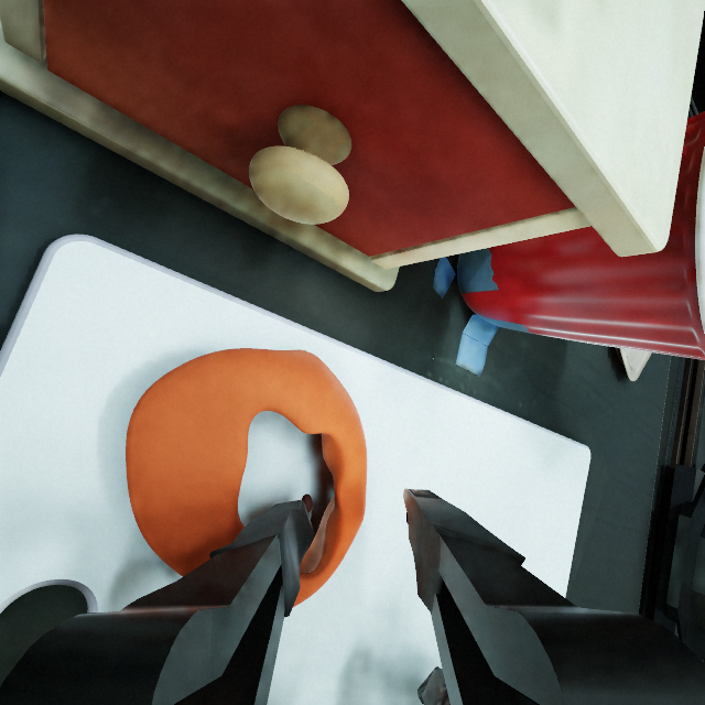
What's the range from the camera to the orange curved toy near [183, 411] (m)? No need to be exact.
0.11 metres

At what distance from the camera does the point at [506, 258] appear (m)? No need to be exact.
0.18 metres

Estimate depth: the point at [22, 260]. Use m. No need to be exact.
0.11 metres

